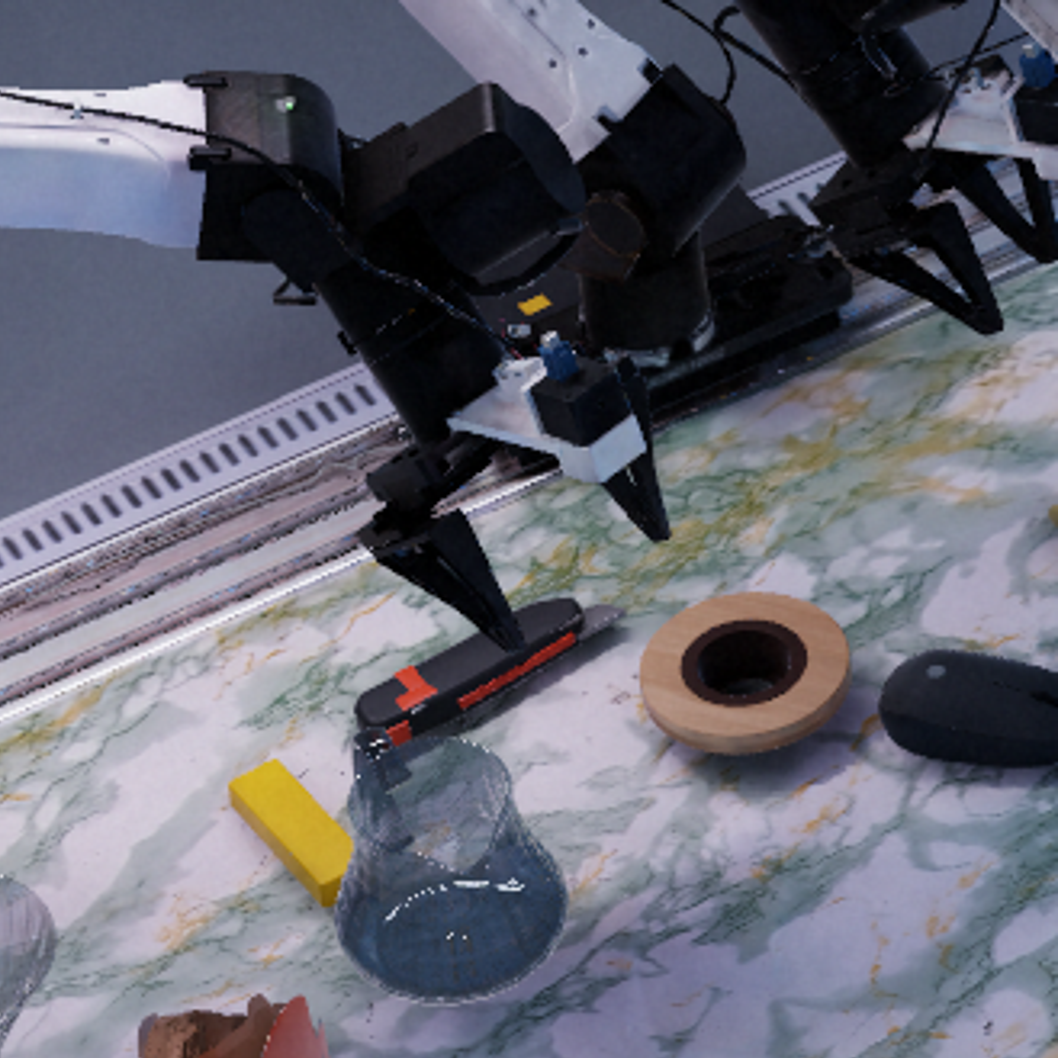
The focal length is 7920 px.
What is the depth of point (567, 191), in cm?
356.7
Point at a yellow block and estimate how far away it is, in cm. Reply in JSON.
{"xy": [284, 795], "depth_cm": 377.0}
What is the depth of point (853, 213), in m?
3.717
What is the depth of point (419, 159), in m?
3.557
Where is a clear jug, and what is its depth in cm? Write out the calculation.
Pixel: (458, 847)
Endpoints: (442, 1002), (468, 739)
Span in pixels = √((468 − 442)² + (1002 − 739)²) = 264 px
Real span ≈ 12.2 cm
Depth = focal length × real span / span in pixels = 7920 × 12.2 / 264 = 366.0 cm
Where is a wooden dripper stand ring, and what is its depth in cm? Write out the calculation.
Pixel: (680, 680)
Endpoints: (639, 673), (851, 673)
Span in pixels = 851 − 639 = 212 px
Real span ≈ 10.1 cm
Depth = focal length × real span / span in pixels = 7920 × 10.1 / 212 = 377.3 cm
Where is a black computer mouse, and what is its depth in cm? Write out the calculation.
Pixel: (972, 718)
Endpoints: (964, 765), (975, 653)
Span in pixels = √((975 − 964)² + (765 − 653)²) = 113 px
Real span ≈ 5.3 cm
Depth = focal length × real span / span in pixels = 7920 × 5.3 / 113 = 371.5 cm
